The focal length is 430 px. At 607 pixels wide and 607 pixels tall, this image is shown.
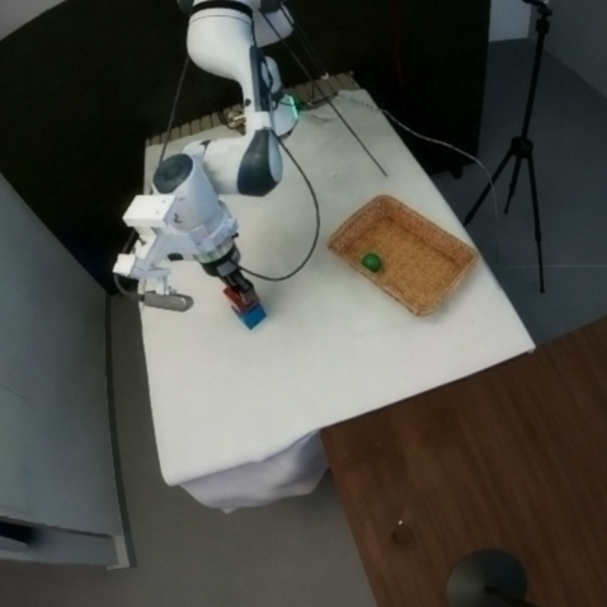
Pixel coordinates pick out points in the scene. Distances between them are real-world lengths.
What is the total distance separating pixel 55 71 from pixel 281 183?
0.90m

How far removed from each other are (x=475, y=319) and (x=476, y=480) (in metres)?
0.33

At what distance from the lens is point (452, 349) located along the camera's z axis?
820 millimetres

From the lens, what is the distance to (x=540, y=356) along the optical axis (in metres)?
0.80

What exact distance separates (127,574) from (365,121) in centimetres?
185.8

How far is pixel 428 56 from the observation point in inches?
58.09

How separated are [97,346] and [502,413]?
5.597 ft

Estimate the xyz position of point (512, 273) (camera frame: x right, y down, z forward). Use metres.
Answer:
(0.902, -0.137, 1.718)

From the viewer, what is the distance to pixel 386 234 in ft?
3.27

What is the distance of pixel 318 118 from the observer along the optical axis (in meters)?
1.28

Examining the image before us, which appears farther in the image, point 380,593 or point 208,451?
point 208,451

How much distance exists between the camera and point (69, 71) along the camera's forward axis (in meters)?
1.18

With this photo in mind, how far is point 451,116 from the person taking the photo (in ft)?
5.74

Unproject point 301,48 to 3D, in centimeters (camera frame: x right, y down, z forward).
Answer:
(-2.3, -90.7, 136.0)

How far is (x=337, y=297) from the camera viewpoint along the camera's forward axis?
37.00 inches

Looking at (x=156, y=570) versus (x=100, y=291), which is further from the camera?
(x=100, y=291)

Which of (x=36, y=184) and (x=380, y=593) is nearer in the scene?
(x=380, y=593)
